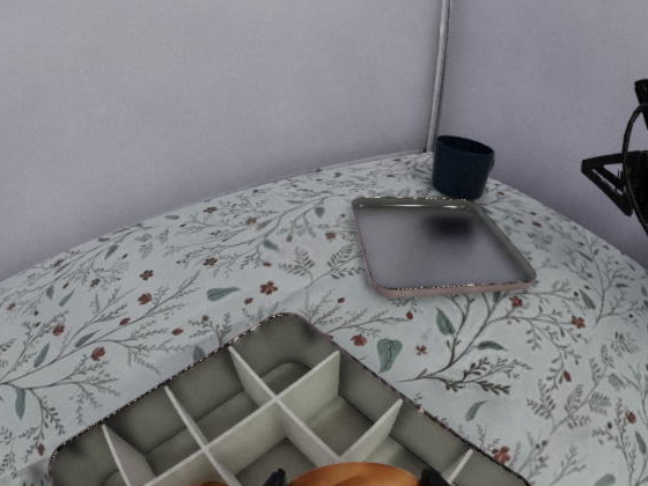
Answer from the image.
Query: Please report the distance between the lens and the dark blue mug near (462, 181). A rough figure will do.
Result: The dark blue mug near (462, 181) sits about 43 cm away.
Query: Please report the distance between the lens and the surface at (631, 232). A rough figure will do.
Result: The surface at (631, 232) sits about 36 cm away.
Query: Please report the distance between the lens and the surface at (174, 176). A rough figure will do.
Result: The surface at (174, 176) sits about 43 cm away.
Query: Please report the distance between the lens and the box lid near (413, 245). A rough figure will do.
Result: The box lid near (413, 245) sits about 34 cm away.
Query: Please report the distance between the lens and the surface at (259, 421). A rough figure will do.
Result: The surface at (259, 421) sits about 14 cm away.
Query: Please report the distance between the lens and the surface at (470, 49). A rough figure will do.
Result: The surface at (470, 49) sits about 54 cm away.
